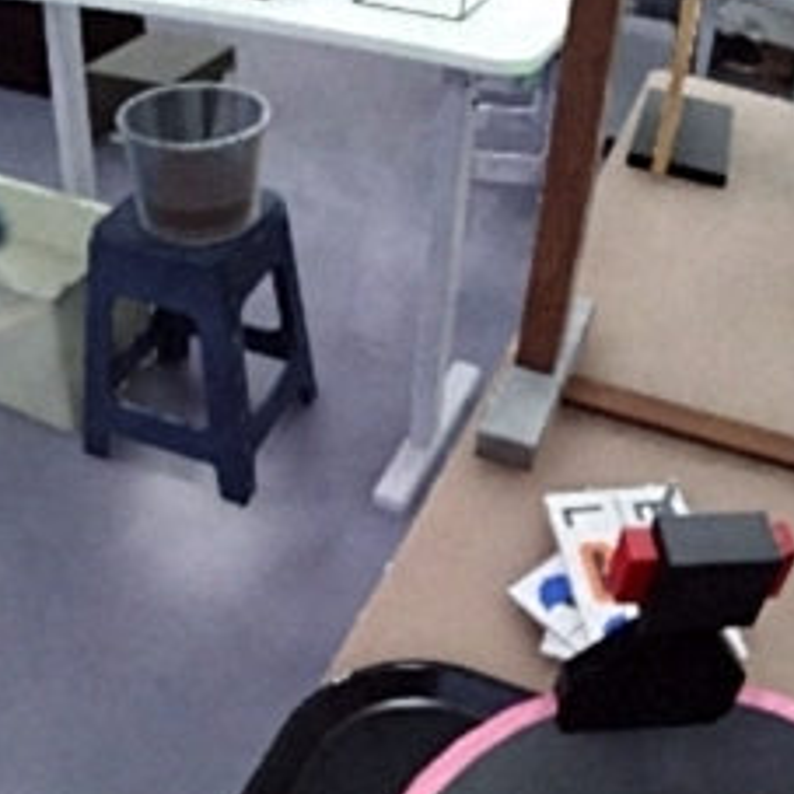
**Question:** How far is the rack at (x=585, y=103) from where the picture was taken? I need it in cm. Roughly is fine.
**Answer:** The z-distance from the camera to the rack at (x=585, y=103) is 46 centimeters.

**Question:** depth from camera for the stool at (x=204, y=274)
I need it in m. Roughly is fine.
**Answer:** From the lens, the stool at (x=204, y=274) is about 1.46 meters away.

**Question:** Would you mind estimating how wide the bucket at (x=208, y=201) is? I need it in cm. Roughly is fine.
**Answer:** Edge to edge, the bucket at (x=208, y=201) spans 20 centimeters.

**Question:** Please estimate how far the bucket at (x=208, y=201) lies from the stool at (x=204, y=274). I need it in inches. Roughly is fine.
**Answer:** The real-world distance between the bucket at (x=208, y=201) and the stool at (x=204, y=274) is approximately 4 inches.

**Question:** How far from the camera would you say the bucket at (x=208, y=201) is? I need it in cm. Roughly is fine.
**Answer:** The bucket at (x=208, y=201) lies at roughly 144 centimeters from the camera.

